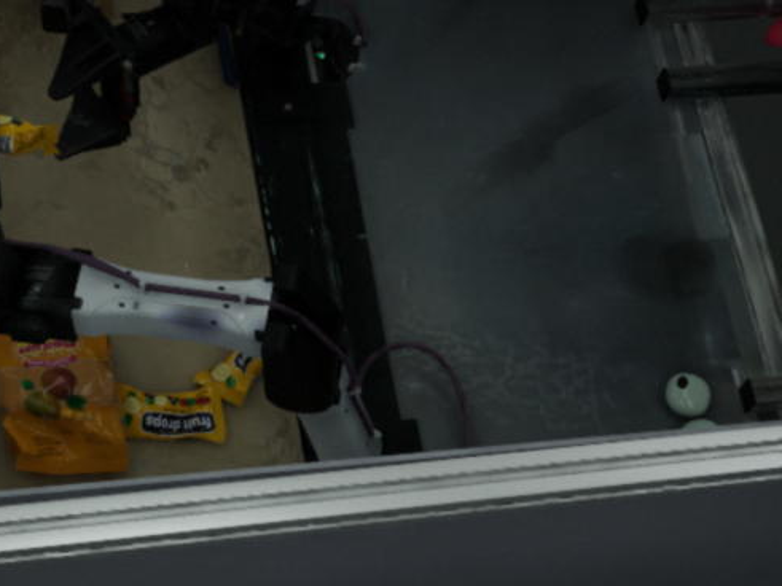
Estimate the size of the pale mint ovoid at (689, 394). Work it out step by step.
True size ≈ 5.0 cm
Edge pixels: (666, 394), (710, 394)
Apparent size = 710 − 666 = 44 px
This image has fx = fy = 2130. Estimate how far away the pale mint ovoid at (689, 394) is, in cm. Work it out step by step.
Depth = focal length × true size / apparent size = 2130 × 5.0 / 44 = 242.0 cm
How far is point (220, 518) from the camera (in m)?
1.300
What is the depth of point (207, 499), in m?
1.304
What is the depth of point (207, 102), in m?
2.537
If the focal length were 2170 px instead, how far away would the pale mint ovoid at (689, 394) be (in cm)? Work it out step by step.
Depth = focal length × true size / apparent size = 2170 × 5.0 / 44 = 246.6 cm
